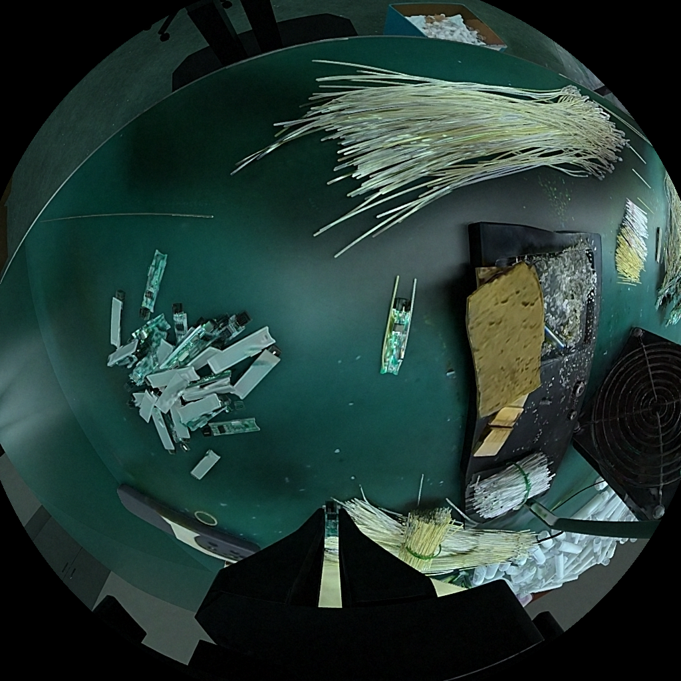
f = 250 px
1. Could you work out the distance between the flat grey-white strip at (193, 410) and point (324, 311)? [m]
0.088 m
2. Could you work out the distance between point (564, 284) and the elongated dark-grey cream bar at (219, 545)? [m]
0.332 m
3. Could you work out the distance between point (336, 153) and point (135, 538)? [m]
0.513 m
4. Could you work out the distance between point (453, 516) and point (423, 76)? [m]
0.302 m
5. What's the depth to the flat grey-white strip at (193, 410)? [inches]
4.6 in
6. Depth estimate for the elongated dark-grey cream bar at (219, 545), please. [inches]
6.5 in
